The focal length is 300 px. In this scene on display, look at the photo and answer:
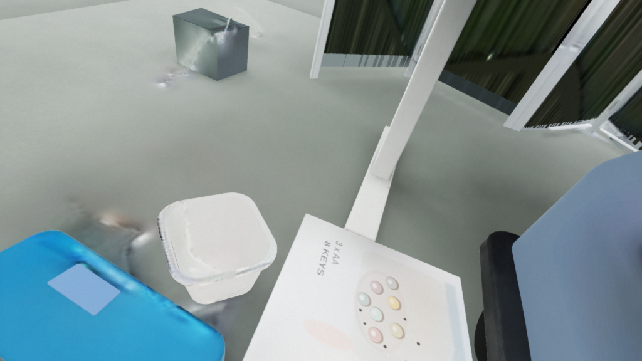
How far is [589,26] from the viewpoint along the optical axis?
1028 millimetres

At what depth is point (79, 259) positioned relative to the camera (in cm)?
44.3

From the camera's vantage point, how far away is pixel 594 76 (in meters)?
1.208

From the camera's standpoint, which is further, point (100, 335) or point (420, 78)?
point (420, 78)

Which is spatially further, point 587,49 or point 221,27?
point 587,49

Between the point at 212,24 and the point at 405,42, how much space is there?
0.828 metres

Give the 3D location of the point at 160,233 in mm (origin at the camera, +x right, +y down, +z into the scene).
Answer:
(-231, 76, 435)

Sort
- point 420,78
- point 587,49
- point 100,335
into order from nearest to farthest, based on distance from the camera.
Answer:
1. point 100,335
2. point 420,78
3. point 587,49

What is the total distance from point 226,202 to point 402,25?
1154 mm

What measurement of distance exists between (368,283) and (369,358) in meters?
0.087

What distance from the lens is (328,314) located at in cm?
34.3

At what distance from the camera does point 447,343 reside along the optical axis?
0.349 meters

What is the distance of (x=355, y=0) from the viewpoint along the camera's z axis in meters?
1.107

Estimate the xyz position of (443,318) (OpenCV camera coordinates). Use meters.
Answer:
(0.151, 0.170, 0.371)

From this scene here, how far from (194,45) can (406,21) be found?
0.859 metres

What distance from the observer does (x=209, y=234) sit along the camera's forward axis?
0.540 m

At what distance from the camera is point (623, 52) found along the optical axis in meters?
1.164
